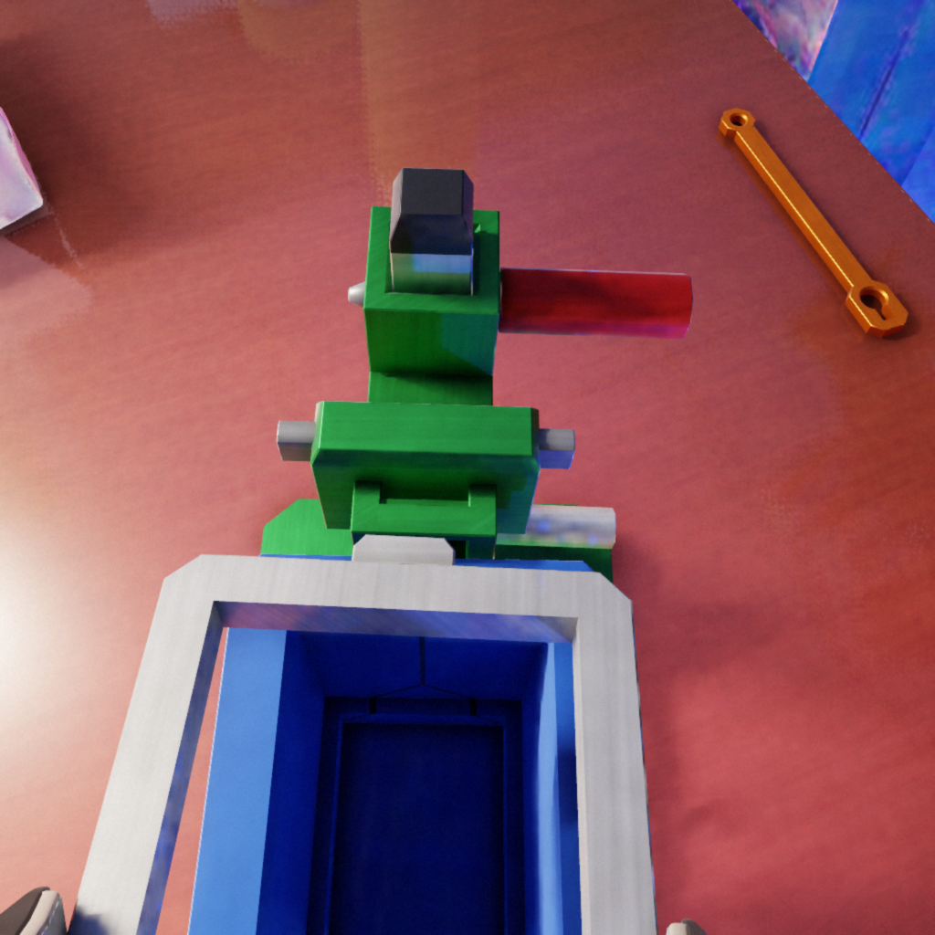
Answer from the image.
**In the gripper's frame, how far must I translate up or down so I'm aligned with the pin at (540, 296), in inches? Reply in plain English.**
The gripper's vertical error to the pin at (540, 296), expressed in its own frame, is 1.8 in up.

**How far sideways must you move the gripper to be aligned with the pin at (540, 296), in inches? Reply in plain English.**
Compared with the fingertips, the pin at (540, 296) sits off to the side by 0.9 in right.

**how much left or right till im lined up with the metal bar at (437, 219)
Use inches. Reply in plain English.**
The side offset from the fingertips to the metal bar at (437, 219) works out to 0.2 in right.

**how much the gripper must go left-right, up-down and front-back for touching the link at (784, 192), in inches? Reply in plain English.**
Using the gripper's own axes, the move from the fingertips to the link at (784, 192) is 5.4 in right, 1.6 in up and 13.1 in forward.

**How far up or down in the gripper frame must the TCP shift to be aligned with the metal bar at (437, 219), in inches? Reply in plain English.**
From the hand camera's perspective, the metal bar at (437, 219) is offset from the gripper centerline by 2.4 in up.

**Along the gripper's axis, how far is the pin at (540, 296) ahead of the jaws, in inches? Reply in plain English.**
Moving straight along its axis, the tool tip reaches the level of the pin at (540, 296) after 4.1 in.

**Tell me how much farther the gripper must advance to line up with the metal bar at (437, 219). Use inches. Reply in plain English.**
The forward offset of the metal bar at (437, 219) from the gripper's fingertips along the gripper's axis is 3.4 in.

